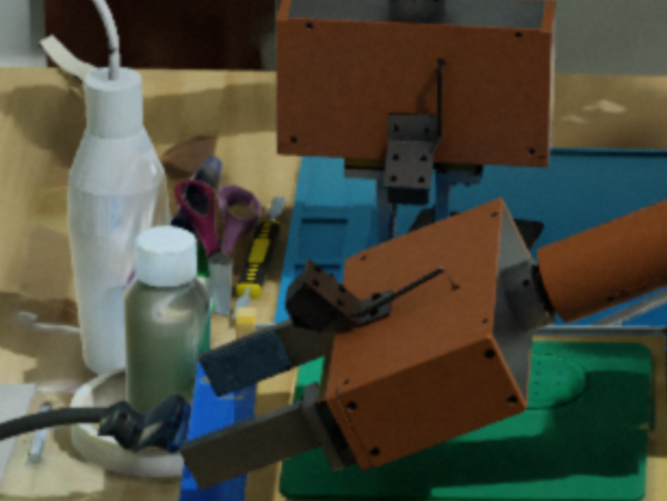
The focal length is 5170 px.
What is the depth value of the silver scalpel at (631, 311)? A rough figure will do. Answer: The silver scalpel at (631, 311) appears at a camera distance of 10 ft.
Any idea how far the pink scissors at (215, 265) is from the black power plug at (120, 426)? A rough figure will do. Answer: The straight-line distance between the pink scissors at (215, 265) and the black power plug at (120, 426) is 1 ft.
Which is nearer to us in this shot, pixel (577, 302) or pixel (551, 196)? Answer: Pixel (577, 302) and pixel (551, 196) differ in depth, and the closer of them is pixel (577, 302).
